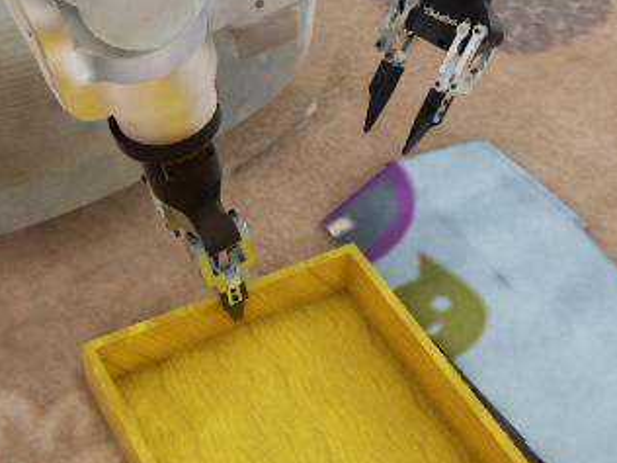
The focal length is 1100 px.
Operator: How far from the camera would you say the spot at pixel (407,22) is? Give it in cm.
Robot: 90.3
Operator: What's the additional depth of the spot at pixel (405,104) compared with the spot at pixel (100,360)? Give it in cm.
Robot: 28.0
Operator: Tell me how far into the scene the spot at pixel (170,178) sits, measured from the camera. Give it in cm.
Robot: 67.0
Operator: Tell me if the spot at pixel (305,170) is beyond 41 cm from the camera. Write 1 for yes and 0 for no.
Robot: 1
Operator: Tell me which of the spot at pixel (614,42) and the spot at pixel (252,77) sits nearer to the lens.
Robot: spot at pixel (252,77)
